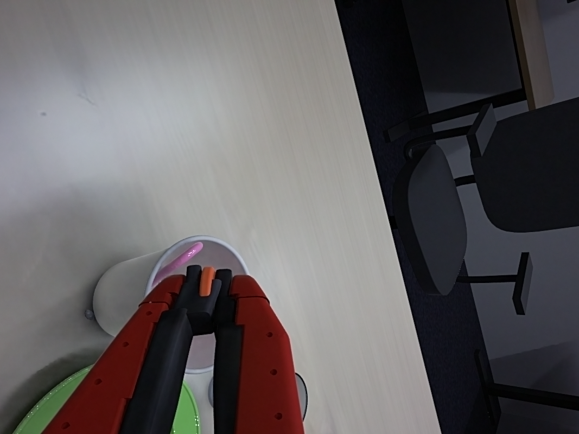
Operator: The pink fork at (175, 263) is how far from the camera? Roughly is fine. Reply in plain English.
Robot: The depth is 19 cm.
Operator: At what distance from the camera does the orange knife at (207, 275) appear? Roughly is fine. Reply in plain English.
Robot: It's 11 cm away.
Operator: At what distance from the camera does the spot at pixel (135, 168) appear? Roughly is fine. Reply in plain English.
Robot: Approximately 28 cm.
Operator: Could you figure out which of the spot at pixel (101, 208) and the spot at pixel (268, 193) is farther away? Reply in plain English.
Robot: The spot at pixel (268, 193), I'd say.
